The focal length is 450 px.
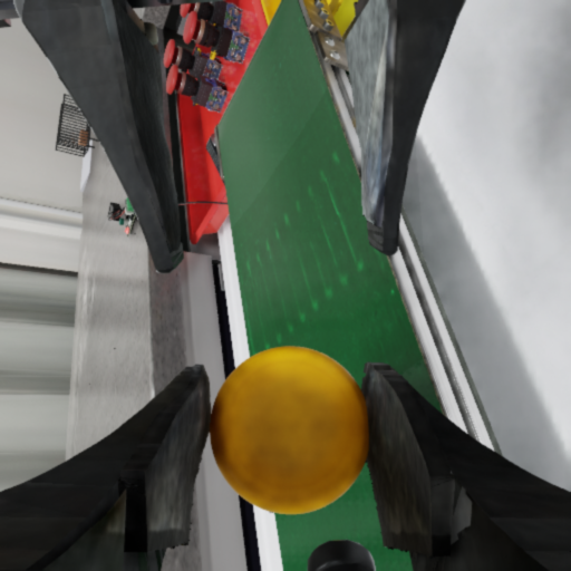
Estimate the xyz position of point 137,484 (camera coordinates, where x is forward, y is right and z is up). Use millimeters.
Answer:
(63, -21, -28)

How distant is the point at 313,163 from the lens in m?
0.284

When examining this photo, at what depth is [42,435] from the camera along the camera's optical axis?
0.915 meters

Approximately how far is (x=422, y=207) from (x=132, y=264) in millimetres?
400

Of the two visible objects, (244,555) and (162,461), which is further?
(244,555)

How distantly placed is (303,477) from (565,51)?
24.5cm

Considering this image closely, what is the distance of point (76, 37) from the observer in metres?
0.104

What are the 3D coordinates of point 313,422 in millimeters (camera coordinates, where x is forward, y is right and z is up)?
(102, 6, -31)

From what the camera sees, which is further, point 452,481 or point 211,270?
point 211,270

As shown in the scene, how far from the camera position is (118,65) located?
4.22 inches

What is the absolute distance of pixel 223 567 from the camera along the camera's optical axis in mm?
399

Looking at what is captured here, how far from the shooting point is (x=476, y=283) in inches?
9.94

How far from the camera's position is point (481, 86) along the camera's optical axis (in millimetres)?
266

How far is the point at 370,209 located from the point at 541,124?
0.155 meters

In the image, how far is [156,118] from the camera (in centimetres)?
13.1

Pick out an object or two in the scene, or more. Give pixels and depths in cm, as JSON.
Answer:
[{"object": "yellow button", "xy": [315, 410], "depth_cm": 10.2}]

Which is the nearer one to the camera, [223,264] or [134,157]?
[134,157]

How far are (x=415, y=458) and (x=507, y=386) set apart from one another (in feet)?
0.606
